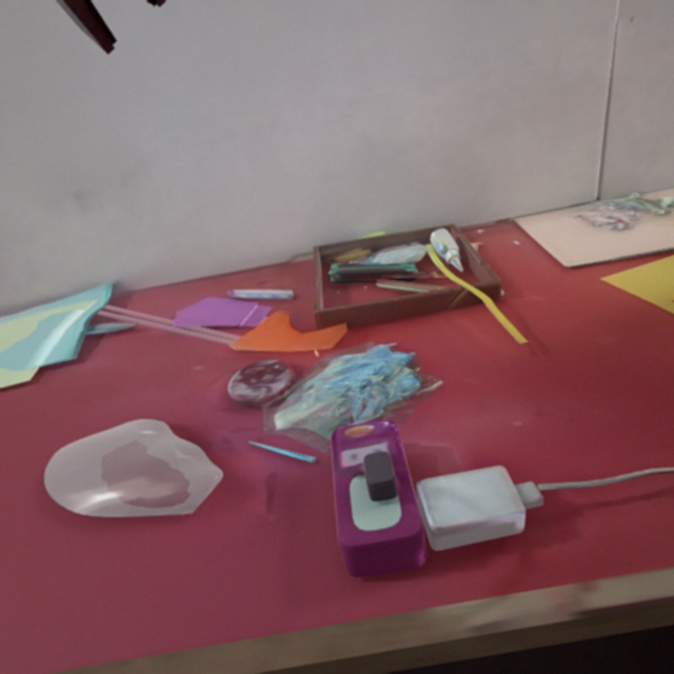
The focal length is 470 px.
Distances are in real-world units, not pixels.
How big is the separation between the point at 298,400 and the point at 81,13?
321 millimetres

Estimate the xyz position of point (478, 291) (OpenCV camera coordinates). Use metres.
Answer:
(0.157, -0.051, 0.516)

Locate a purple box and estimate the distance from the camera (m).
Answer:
(378, 533), 0.275 m

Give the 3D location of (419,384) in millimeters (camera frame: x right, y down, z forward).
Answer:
(77, 45, 433)

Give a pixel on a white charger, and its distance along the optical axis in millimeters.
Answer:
(496,511), 282 millimeters

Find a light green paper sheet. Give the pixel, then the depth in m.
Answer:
[7, 339], 0.666 m

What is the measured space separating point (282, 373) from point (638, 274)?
0.425 meters

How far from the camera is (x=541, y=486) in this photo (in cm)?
29.8

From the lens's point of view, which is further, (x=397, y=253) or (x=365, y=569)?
(x=397, y=253)

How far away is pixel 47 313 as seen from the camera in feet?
2.329

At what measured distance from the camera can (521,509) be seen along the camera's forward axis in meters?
0.280

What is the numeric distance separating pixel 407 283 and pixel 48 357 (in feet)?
1.561

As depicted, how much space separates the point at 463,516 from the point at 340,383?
0.606 ft

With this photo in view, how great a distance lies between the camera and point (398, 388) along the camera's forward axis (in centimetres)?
42.5

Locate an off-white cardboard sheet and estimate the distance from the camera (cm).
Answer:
(548, 226), 69.0 cm

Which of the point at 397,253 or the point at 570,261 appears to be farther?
the point at 397,253

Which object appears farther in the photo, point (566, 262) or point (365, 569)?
point (566, 262)

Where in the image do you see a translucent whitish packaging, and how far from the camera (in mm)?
(118, 472), 377 mm

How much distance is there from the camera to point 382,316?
1.791ft

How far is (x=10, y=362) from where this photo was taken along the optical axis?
24.17 inches

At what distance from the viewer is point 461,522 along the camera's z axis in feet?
0.916

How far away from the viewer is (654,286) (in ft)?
1.676
